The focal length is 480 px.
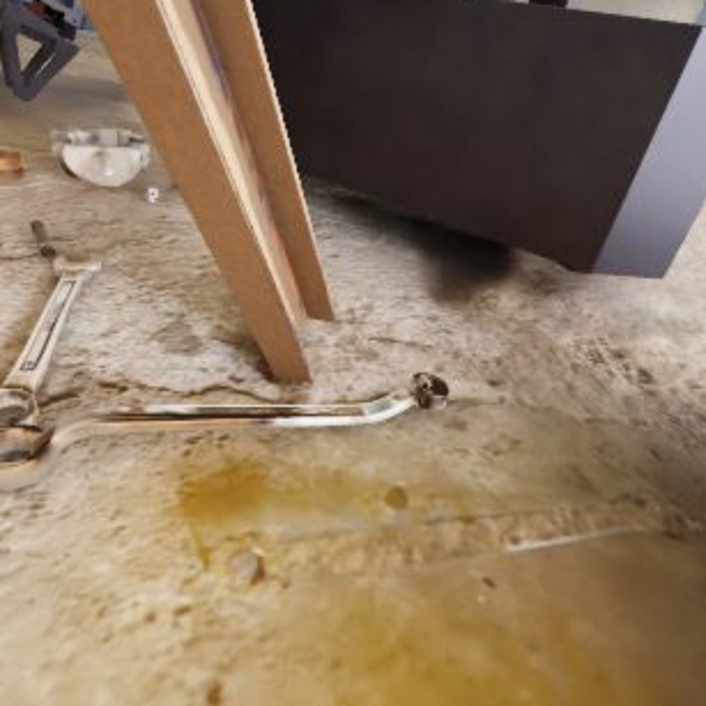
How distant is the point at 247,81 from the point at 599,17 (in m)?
0.341

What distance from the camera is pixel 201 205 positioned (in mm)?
199

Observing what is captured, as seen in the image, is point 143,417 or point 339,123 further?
point 339,123

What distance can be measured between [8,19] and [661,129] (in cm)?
59.3

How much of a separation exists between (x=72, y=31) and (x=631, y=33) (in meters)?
0.536

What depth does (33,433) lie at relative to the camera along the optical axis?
23.1 centimetres

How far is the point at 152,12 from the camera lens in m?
0.134

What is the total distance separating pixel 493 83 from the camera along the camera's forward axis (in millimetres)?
435

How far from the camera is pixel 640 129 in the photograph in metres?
0.390

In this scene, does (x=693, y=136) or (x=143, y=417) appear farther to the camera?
(x=693, y=136)

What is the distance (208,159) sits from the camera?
0.580 ft

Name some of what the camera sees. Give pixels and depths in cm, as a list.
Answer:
- silver ring spanner [238, 415]: 25.9 cm
- grey notched open casing [77, 148]: 52.1 cm
- silver combination wrench [44, 330]: 30.1 cm

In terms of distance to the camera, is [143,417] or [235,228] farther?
[143,417]

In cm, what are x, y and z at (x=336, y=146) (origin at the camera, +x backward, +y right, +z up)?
(-55.2, -2.0, 25.1)

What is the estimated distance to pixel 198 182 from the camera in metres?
0.188

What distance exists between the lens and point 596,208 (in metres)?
0.432

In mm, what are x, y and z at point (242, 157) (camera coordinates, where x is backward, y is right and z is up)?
(-228, -55, 98)

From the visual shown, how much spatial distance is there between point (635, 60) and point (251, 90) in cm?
34.5
